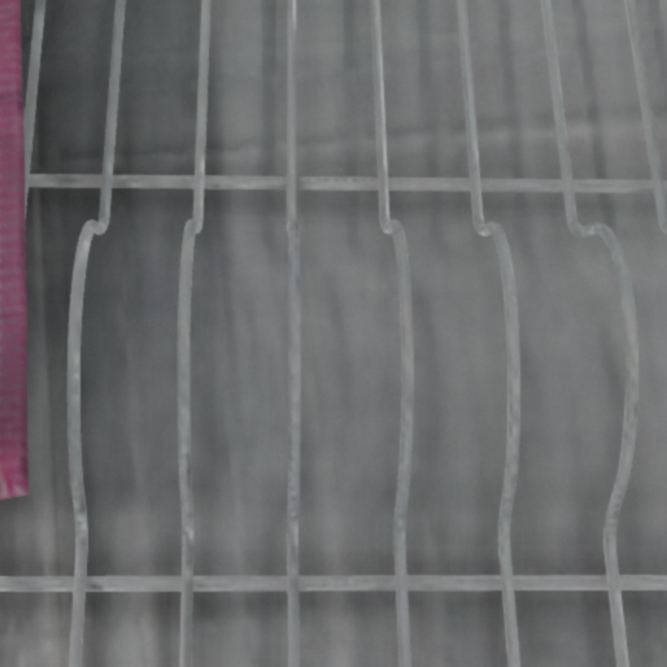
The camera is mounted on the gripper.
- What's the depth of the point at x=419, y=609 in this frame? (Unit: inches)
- Approximately 10.4 in.
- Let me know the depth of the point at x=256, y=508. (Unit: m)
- 0.277 m from the camera.
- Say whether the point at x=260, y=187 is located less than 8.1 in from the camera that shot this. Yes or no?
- no
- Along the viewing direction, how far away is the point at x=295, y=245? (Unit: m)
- That's 0.253 m.
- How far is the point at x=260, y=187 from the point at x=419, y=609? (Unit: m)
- Around 0.133 m.
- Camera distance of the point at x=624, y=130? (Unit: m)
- It's roughly 0.352 m from the lens.
